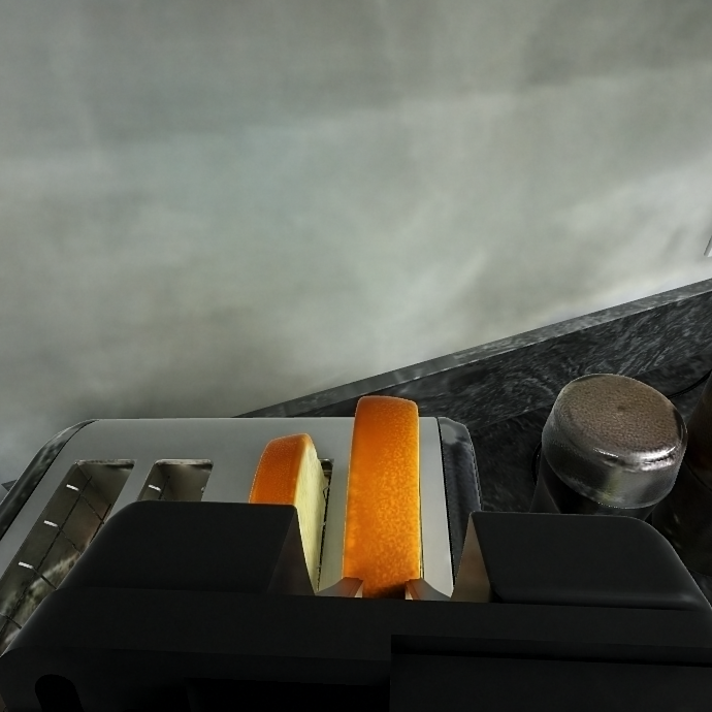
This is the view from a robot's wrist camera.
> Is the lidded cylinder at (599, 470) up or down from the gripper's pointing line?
Down.
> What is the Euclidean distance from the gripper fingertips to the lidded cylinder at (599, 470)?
18.8 cm.
